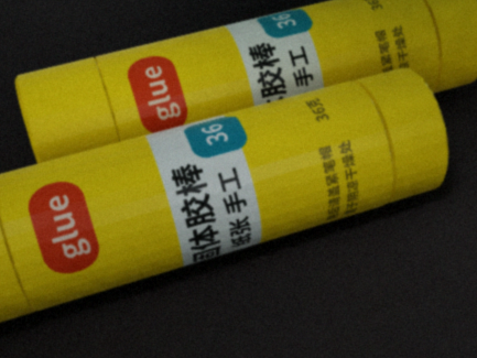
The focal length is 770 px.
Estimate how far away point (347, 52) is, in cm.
18.8
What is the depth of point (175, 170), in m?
0.160
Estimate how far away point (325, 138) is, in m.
0.166
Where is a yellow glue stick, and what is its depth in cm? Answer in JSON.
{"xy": [58, 250], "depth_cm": 15.5}
